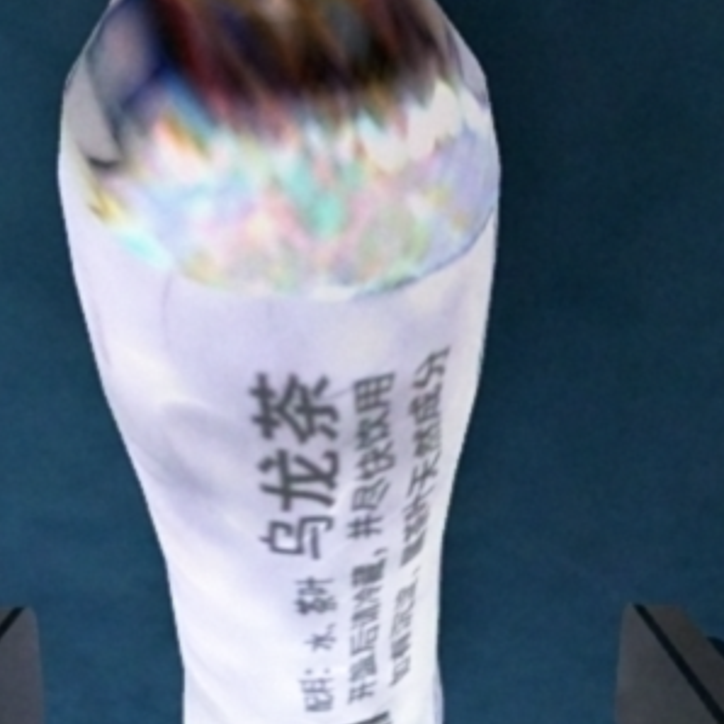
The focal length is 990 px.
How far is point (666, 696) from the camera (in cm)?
12.5
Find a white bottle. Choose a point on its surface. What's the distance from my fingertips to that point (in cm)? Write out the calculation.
Where the fingertips would meet: pixel (332, 647), depth ≈ 15.2 cm
White bottle: pixel (270, 431), depth ≈ 13.6 cm
Ahead = object depth - fingertip depth = 13.6 - 15.2 = -1.6 cm
Right of the fingertips ≈ -0.8 cm
Down from the fingertips ≈ -3.2 cm
Total distance = sqrt(ahead^2 + right^2 + down^2) = sqrt((-1.6)^2 + (-0.8)^2 + (-3.2)^2) = 3.7 cm
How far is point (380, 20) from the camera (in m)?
0.116
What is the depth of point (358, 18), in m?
0.115
